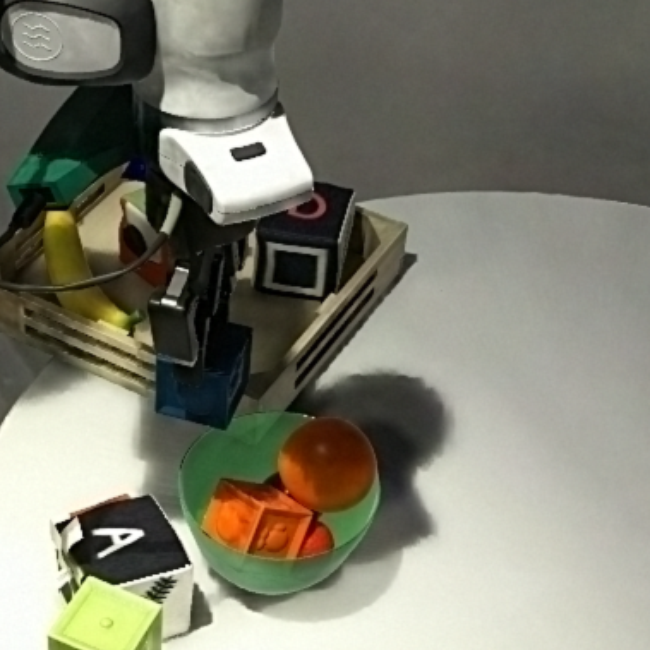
The distance between the lens and the toy orange at pixel x=318, y=474 is 117 cm.
A straight line from the light green cube at pixel x=122, y=647 to the toy orange at pixel x=318, y=474 would be 25 cm long.
The point at x=568, y=352 is at a depth of 146 cm.
As the crow flies, the point at x=532, y=210 to the point at x=568, y=352 is 21 cm.
Seen from the camera, the point at x=158, y=273 lies further off than the light green cube at pixel x=122, y=647 by about 47 cm.
The camera is separated from the point at x=441, y=108 by 181 cm.
